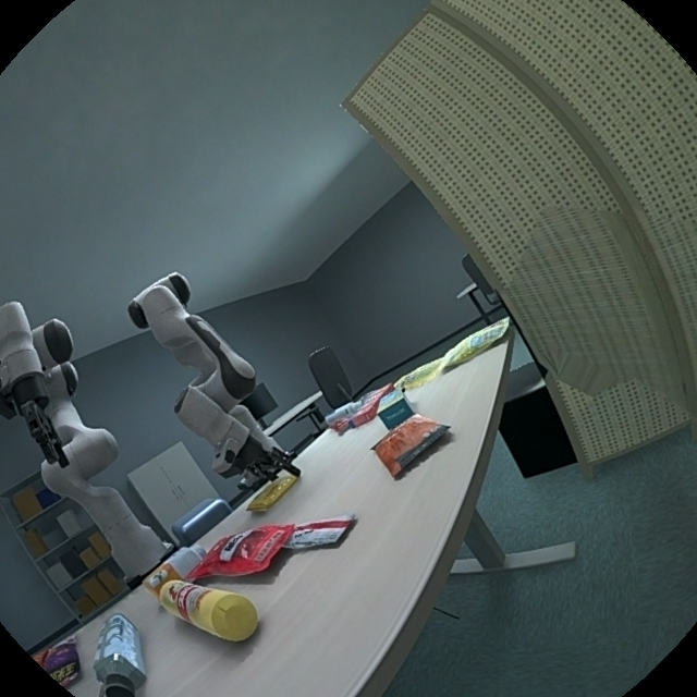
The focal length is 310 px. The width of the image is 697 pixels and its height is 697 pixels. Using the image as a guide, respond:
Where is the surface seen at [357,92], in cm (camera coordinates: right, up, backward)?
(3.3, 91.9, -82.4)

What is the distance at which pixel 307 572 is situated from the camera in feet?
0.961

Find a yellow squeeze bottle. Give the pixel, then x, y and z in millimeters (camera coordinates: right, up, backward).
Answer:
[191,603], at (-176, -286, -224)

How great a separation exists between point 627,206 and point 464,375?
2.205ft

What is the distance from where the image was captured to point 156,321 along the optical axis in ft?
2.236

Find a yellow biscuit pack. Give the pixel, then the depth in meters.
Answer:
(257, 504), 0.608 meters

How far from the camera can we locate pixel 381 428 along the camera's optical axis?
0.692 metres

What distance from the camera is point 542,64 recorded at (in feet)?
1.429

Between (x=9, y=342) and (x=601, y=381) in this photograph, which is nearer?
(x=9, y=342)

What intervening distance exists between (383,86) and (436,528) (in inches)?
46.47

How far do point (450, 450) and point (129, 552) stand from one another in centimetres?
78.5

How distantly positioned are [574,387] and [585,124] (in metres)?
0.798

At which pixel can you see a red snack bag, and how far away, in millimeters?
(243,554), 351 millimeters

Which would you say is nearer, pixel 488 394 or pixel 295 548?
pixel 295 548

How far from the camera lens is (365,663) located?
0.133m

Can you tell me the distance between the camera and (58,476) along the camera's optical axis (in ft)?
1.519

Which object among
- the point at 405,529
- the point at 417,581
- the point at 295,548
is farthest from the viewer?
the point at 295,548

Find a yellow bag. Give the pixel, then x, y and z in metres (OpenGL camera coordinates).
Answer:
(497,331), at (0.383, 0.043, -0.722)

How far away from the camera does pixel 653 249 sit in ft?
1.641

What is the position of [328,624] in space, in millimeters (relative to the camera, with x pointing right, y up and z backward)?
(-18, -244, -191)

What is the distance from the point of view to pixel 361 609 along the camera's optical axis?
196 mm
